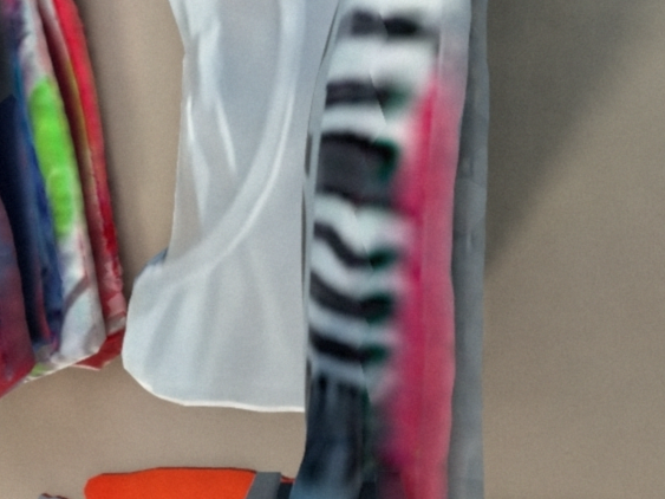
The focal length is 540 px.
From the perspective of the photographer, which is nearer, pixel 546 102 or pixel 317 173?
pixel 317 173

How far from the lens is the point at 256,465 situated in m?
0.268

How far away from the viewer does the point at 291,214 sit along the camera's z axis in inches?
8.04

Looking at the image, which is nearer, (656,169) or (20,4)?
(656,169)

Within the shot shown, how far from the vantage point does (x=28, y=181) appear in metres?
0.299

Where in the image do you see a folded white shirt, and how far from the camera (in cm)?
[306, 62], 19.7 cm

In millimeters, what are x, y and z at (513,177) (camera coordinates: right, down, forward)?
(63, -26, 185)

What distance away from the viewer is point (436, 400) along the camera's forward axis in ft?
0.304

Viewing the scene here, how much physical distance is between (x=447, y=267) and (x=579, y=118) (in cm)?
11.1

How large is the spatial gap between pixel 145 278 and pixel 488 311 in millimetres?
156

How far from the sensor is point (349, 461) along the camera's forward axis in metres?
0.089

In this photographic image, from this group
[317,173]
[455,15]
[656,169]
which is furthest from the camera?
[656,169]

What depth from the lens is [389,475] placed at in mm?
91

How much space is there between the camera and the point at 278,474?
0.092m

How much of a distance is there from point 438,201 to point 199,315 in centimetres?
17.1

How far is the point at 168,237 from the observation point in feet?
0.960

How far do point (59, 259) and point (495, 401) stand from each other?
224 mm

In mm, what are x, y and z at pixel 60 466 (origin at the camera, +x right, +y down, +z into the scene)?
(-166, 130, 365)
